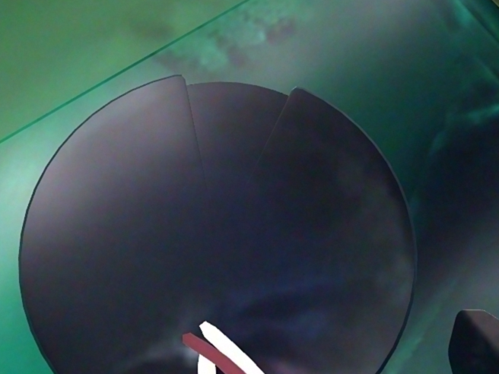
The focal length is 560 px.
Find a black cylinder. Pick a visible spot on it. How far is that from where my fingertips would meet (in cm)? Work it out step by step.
Where the fingertips would meet: at (207, 334), depth ≈ 9.8 cm
Black cylinder: at (172, 292), depth ≈ 10.3 cm
Ahead = object depth - fingertip depth = 10.3 - 9.8 = 0.5 cm
Right of the fingertips ≈ -0.7 cm
Down from the fingertips ≈ -0.7 cm
Distance = √(ahead² + right² + down²) = √(0.5² + (-0.7)² + (-0.7)²) = 1.1 cm
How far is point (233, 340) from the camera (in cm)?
10.1
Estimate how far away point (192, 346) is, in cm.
9.8
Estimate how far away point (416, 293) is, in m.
0.20
